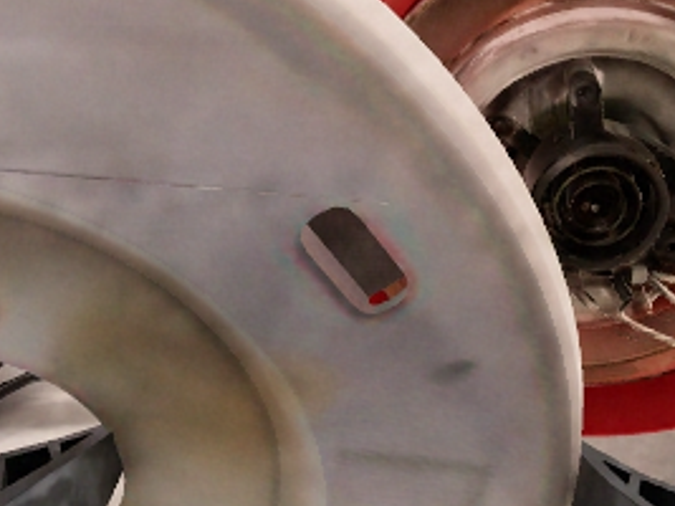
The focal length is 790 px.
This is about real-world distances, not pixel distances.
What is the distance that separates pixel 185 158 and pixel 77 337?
3.4cm

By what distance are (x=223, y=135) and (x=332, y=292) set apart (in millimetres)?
22

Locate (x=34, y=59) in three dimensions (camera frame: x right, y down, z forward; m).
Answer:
(-0.030, -0.019, 0.079)

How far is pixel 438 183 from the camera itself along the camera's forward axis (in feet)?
0.273

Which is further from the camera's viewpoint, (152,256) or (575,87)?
(575,87)

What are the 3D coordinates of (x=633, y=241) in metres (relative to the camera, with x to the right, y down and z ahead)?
(0.086, -0.003, 0.223)

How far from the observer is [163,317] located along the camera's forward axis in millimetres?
101

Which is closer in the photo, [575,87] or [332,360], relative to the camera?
[332,360]

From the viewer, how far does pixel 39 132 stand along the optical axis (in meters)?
0.082

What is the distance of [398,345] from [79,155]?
0.042 metres

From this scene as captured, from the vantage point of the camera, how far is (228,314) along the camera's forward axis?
0.093 metres

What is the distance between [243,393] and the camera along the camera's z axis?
0.107 m

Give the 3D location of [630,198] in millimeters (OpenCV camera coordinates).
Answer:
(85, -16, 223)

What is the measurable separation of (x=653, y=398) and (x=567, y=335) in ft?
0.606

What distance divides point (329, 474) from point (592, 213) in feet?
0.480

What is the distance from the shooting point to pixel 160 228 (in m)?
0.087

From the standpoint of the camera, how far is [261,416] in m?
0.109

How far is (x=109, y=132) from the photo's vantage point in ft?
0.269

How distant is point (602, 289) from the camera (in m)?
0.259

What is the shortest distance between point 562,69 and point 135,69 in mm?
176
